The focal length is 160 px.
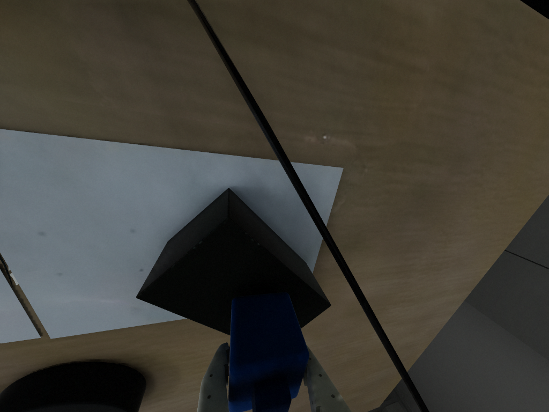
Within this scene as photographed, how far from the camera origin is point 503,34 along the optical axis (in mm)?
167

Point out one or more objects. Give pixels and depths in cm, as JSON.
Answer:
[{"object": "black box", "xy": [181, 285], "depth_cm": 11.2}, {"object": "blue block", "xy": [283, 363], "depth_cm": 8.3}]

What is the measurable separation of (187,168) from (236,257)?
0.291ft

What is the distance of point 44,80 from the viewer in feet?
0.34

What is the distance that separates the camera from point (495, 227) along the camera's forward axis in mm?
320

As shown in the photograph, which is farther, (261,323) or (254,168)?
(254,168)

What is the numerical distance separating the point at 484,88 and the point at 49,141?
0.42 m

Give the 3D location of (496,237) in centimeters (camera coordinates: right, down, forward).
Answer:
(46.3, 6.6, 33.8)

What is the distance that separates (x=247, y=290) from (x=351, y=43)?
22.2cm

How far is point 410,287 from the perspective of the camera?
33.2 centimetres

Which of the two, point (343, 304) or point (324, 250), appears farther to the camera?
point (343, 304)

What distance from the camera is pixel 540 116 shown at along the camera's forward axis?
0.23m

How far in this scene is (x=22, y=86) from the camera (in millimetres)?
102

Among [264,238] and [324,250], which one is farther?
[324,250]

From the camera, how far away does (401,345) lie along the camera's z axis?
0.45 m

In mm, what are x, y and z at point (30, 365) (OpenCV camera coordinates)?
(-275, 180, 183)

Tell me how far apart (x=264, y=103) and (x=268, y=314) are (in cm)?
16.1

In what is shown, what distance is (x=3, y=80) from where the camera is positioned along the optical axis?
100 mm
